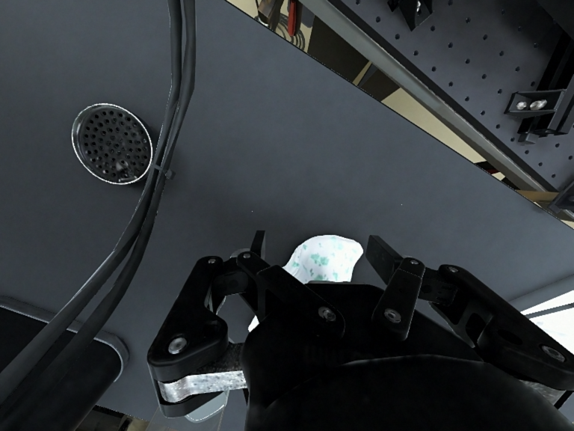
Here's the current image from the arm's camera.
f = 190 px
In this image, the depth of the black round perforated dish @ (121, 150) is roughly 0.222 m.
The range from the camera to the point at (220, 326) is 0.066 m.
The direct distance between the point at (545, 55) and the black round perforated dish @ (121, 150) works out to 0.532 m.
